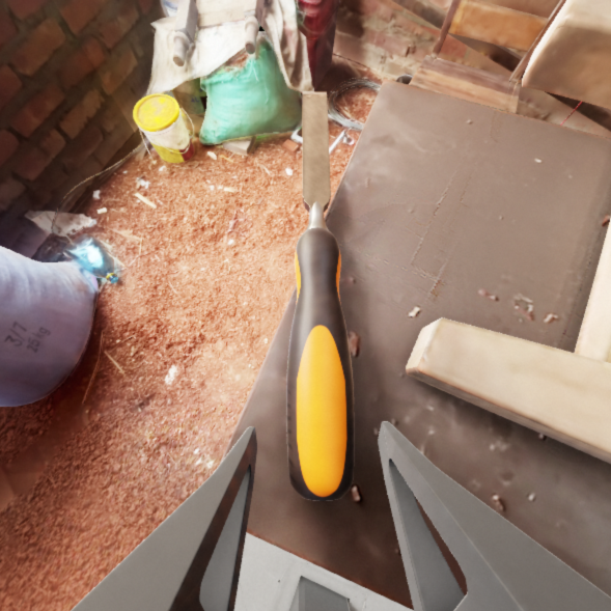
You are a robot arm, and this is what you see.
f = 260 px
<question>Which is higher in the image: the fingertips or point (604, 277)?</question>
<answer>point (604, 277)</answer>
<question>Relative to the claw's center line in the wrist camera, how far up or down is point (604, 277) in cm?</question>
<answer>up: 5.5</answer>
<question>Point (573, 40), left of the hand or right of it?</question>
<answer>right</answer>
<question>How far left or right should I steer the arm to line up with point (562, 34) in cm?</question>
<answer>right: 16.1</answer>
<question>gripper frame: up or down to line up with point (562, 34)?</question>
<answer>up</answer>
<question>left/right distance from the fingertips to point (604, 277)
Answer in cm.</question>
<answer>right: 16.6</answer>
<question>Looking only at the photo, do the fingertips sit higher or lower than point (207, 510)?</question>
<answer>higher</answer>
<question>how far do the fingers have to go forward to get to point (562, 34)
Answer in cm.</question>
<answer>15.7</answer>
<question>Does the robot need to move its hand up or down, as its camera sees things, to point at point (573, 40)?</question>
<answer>up</answer>
